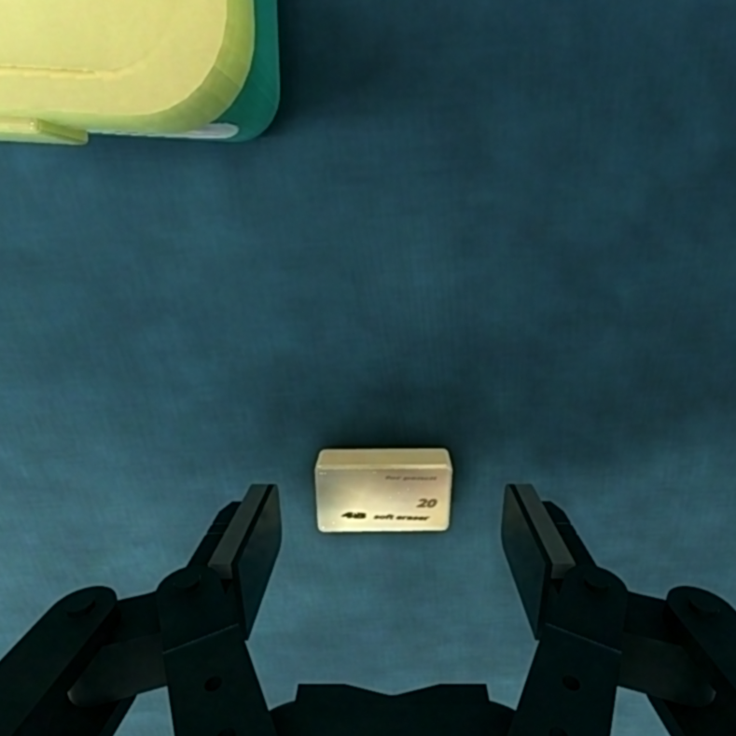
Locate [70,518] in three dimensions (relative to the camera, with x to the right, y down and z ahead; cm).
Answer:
(-10.7, 5.5, 17.6)

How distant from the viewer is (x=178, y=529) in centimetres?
17.5

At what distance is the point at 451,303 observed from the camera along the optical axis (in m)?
0.147

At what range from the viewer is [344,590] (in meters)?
0.180

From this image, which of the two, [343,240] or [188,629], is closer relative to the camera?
[188,629]

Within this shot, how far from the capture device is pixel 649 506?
0.164m

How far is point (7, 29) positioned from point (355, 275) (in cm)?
9.0

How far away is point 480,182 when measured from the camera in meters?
0.137

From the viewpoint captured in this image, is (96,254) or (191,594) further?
(96,254)

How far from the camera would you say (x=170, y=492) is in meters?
0.171

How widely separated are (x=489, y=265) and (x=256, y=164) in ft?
0.237

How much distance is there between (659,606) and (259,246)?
0.135 meters

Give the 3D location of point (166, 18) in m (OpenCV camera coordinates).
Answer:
(-0.027, -0.047, 0.069)

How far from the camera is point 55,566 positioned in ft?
0.599

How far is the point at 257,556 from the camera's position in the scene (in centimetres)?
11.9

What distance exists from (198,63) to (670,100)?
0.407 feet

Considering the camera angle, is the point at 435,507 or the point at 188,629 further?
the point at 435,507
